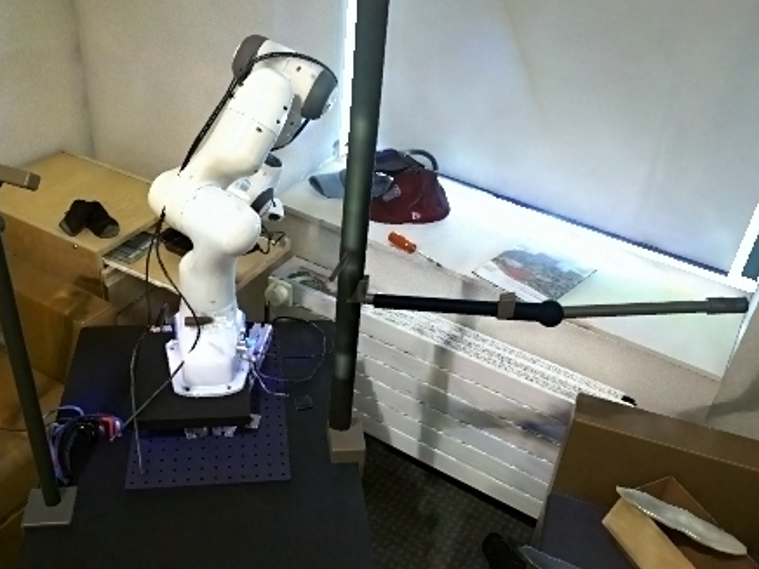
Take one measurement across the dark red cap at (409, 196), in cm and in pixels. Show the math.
Physical size ≈ 20.5 cm
Edges: (378, 196), (447, 196)
Apparent size = 447 - 378 = 69 px
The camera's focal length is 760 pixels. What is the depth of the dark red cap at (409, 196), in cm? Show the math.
Distance from the camera = focal length × physical size / apparent size = 760 × 20.5 / 69 = 225.8 cm
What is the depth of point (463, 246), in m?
2.11
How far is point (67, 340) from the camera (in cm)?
193.6
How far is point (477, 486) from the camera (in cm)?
216.9
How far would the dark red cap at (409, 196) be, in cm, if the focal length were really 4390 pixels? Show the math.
Distance from the camera = focal length × physical size / apparent size = 4390 × 20.5 / 69 = 1304.3 cm
